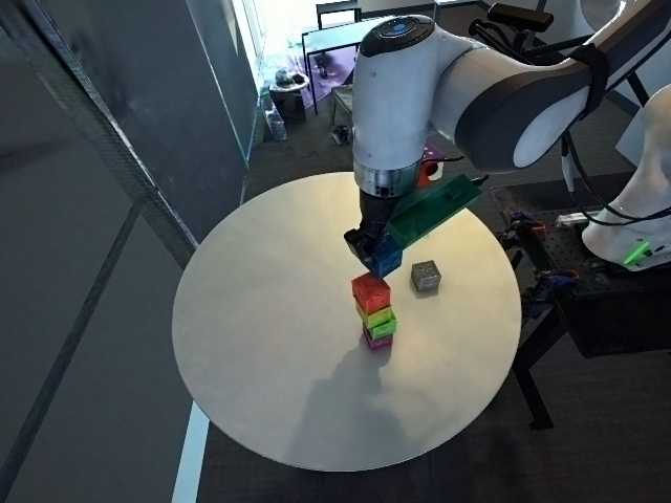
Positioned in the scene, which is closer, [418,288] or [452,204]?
[452,204]

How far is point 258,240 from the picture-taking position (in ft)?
3.287

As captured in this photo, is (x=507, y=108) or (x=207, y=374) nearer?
(x=507, y=108)

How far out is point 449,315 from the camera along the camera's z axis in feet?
2.561

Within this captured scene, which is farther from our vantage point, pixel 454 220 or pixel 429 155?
pixel 454 220

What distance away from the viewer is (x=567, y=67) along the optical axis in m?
0.291

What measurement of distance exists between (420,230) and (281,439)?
51.8 cm

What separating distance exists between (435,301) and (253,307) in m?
0.468

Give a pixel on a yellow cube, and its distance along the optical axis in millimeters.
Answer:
[372, 322], 652 millimeters

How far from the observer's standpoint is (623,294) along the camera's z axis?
81.8 centimetres

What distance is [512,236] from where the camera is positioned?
0.991 meters

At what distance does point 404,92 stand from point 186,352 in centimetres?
74.8

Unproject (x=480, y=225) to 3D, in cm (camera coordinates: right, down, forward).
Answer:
(43.0, -7.6, 95.9)

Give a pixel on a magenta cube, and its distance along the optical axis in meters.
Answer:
(377, 344), 0.728 meters

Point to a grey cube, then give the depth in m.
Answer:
(419, 271), 0.810 m

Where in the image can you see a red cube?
[366, 288]

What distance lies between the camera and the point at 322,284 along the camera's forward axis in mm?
873

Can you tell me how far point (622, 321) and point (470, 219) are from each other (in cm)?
43.5

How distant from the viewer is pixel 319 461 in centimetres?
61.1

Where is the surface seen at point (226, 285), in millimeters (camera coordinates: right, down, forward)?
(-302, 95, 900)

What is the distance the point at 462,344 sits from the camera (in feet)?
2.404
